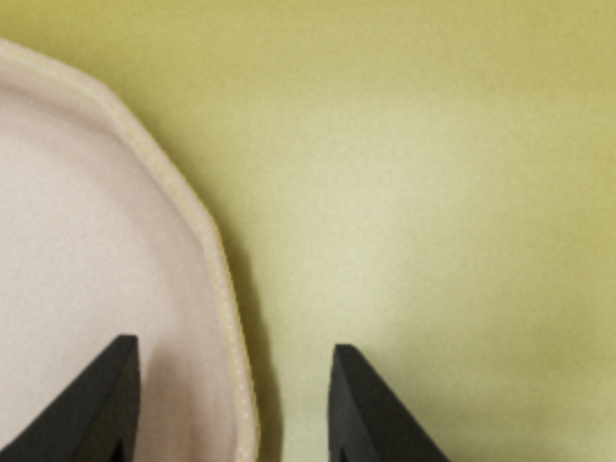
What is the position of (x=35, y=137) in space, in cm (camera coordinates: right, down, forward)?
(-5.3, -1.8, 13.2)

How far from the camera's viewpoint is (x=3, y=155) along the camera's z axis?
0.433 feet

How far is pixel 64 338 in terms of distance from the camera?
4.86 inches

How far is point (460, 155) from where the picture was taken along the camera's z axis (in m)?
0.122

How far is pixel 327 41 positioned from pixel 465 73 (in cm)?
2.6

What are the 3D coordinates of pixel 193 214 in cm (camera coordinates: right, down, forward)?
(-1.8, -0.3, 10.7)

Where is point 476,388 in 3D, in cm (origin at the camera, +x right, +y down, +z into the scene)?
(2.6, 2.4, 11.6)

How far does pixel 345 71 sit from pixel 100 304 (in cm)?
6.1

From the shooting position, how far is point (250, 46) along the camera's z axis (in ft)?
0.430

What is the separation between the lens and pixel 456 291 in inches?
4.67

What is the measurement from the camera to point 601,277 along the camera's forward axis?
11.6 cm

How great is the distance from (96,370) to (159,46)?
6.8 centimetres

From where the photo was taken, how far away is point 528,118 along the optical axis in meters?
0.122

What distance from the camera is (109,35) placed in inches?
5.34

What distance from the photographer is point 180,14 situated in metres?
0.134
